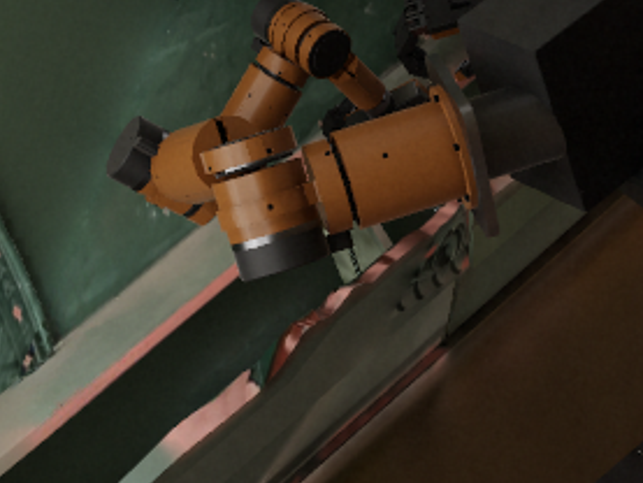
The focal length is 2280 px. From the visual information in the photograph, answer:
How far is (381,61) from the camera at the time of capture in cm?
376.3

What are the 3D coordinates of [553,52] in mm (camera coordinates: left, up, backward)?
(-295, 240, -2902)

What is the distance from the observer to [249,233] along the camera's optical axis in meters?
2.919

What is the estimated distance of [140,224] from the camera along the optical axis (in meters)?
3.533

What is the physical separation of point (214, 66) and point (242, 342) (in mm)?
484

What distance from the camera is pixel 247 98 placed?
10.517 feet

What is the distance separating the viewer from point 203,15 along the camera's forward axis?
3.495 meters

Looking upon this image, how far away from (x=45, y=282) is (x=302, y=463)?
0.496 metres

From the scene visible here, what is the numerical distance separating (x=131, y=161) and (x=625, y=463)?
1088 millimetres

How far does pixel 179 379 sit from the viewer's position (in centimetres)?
367.7

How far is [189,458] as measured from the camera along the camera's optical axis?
3140 millimetres

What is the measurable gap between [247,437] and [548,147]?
25.06 inches

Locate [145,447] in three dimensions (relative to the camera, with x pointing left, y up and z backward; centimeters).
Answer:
(28.5, -33.1, -367.0)

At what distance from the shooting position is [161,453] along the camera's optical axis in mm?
3103

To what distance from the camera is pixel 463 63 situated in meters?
3.687

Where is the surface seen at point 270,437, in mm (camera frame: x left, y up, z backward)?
(74, -285, -3300)
